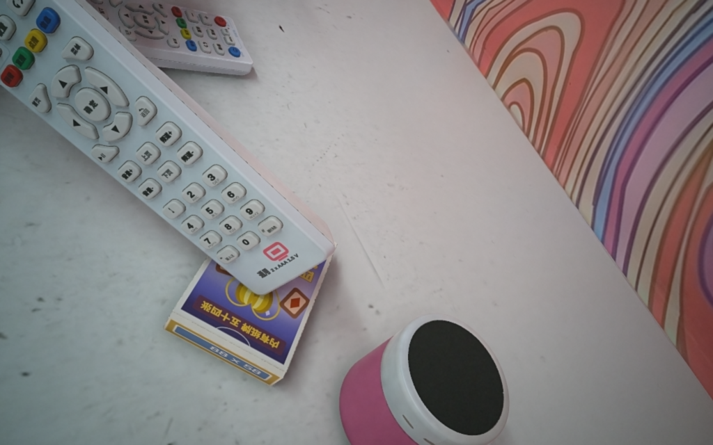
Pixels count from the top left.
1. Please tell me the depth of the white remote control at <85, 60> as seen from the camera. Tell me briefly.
Approximately 18.6 cm.
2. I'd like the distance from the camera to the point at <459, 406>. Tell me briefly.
22.7 cm.
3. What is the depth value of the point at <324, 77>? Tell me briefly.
Somewhere near 42.6 cm.
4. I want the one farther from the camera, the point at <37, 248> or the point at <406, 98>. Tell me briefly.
Looks like the point at <406, 98>.
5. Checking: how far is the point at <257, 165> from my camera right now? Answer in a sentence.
The point at <257, 165> sits about 21.6 cm away.
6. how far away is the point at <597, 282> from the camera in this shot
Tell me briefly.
45.7 cm from the camera.
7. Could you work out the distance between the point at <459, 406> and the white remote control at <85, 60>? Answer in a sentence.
They're about 20.0 cm apart.
